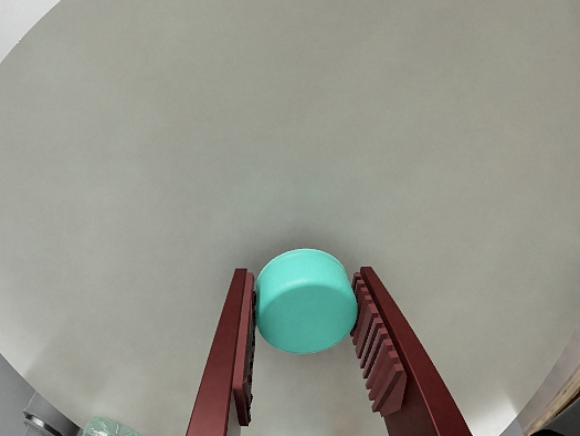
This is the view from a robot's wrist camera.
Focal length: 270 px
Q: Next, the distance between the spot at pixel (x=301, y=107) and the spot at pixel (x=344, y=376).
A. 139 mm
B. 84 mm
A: A
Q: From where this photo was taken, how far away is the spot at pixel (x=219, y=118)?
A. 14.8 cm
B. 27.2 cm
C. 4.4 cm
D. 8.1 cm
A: D
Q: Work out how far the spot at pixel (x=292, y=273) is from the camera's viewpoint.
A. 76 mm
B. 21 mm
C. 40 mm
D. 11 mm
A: A
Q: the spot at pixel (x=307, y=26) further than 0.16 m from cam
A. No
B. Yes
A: A
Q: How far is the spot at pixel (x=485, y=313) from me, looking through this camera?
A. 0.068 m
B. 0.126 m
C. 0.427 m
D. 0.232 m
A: B
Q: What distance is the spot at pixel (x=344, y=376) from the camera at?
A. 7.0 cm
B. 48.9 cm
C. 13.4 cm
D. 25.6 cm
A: C
